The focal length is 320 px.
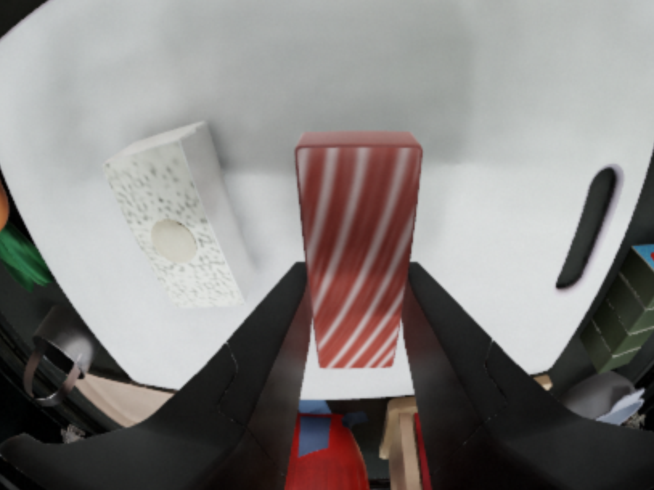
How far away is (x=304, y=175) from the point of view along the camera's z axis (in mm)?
62

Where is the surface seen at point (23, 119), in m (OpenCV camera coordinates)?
(-0.155, -0.060, 0.099)

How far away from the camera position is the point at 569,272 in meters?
0.15

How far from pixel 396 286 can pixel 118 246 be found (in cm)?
14.2

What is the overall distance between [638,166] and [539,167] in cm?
6.7

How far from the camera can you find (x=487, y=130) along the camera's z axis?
3.95 inches

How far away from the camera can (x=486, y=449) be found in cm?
3.6

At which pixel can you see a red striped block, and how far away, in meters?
(347, 302), 0.082 meters

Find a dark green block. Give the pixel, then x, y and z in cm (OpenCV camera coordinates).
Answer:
(646, 269), at (18.7, 1.7, 11.8)

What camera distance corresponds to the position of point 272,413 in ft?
0.17

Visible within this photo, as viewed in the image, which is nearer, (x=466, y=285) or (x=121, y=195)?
(x=121, y=195)

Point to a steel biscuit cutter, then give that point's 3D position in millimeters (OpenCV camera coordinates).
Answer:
[81, 344], at (-192, 78, 188)

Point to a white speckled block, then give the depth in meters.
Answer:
(206, 248), 0.109 meters

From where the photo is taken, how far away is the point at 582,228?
13.0cm

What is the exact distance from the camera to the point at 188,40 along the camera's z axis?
86 millimetres

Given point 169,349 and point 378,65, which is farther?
point 169,349

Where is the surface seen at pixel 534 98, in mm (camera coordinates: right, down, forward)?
(76, -54, 91)

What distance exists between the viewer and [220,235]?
11.0 cm

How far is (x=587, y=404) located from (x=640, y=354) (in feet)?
0.37

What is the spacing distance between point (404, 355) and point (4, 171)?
27.1 cm
